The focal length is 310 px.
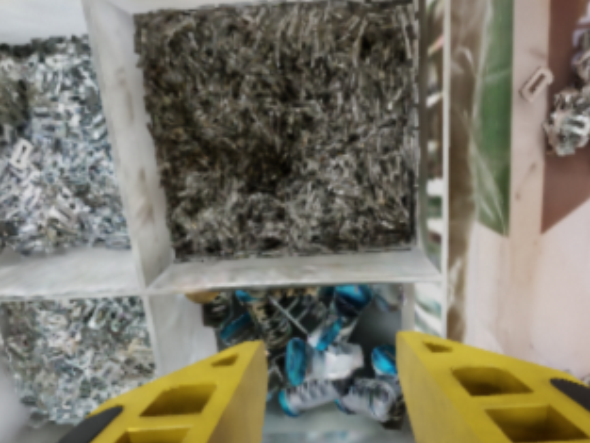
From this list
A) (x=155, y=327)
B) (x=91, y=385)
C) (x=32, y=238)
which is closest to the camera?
(x=155, y=327)

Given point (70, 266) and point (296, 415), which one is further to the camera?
point (296, 415)

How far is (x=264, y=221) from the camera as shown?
11.0 cm

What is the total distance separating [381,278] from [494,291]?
0.07 metres

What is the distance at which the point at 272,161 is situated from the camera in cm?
10.3

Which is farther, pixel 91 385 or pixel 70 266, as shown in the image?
pixel 91 385

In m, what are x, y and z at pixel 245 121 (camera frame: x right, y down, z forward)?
(-0.015, -0.034, 0.095)

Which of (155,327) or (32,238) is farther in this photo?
(32,238)

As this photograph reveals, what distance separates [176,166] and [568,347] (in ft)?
0.57

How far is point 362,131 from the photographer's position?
94 mm

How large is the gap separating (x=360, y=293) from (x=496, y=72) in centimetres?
9.7

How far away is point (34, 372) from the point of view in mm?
149

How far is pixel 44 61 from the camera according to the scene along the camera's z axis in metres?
0.11

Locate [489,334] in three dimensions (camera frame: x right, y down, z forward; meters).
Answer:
(0.084, 0.045, 0.133)

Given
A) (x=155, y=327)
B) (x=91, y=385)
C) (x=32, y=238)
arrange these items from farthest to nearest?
1. (x=91, y=385)
2. (x=32, y=238)
3. (x=155, y=327)

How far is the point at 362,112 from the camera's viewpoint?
3.61 inches

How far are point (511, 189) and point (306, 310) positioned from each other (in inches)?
3.52

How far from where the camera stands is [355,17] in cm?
8.0

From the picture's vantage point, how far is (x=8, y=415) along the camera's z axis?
0.511ft

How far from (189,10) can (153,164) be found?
0.05 m

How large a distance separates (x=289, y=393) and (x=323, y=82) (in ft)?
0.42

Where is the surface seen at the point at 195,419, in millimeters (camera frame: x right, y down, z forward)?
(-16, 32, 60)

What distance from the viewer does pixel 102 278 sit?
0.354 ft
